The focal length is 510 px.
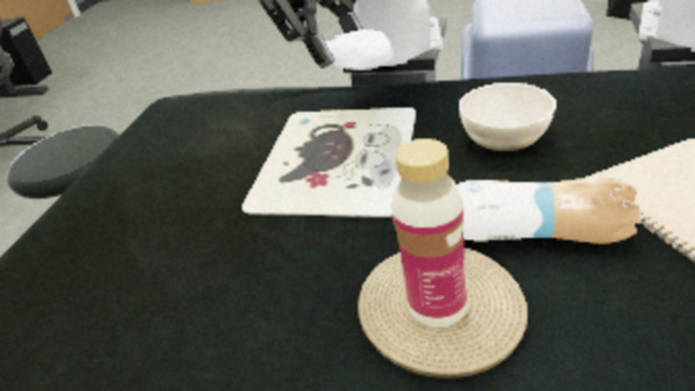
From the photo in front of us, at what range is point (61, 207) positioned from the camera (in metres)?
0.735

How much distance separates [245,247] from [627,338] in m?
0.401

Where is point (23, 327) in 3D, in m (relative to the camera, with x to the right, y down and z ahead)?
(-0.374, 0.152, 0.551)

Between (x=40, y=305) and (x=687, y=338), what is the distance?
0.664m

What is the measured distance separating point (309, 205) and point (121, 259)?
0.822 ft

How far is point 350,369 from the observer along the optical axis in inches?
18.28

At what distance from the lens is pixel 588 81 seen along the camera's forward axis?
812 mm

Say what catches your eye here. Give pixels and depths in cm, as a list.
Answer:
- round woven coaster (416, 350): 46.0 cm
- magenta latte bottle (439, 282): 44.0 cm
- white mouse (356, 48): 57.1 cm
- round bowl (522, 112): 72.7 cm
- orange drink bottle (613, 197): 50.8 cm

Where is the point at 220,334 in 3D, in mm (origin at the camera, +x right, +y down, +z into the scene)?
(-133, 142, 512)

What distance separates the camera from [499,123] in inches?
29.02

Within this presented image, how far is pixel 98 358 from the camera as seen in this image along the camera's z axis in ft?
1.657

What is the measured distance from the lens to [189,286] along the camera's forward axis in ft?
1.873

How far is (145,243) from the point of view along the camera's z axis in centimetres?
64.3

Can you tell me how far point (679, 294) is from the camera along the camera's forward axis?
0.488 metres

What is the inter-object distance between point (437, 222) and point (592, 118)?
0.442 m

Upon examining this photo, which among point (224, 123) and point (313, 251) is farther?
point (224, 123)

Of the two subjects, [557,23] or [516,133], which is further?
[557,23]

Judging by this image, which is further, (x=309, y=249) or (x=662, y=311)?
(x=309, y=249)
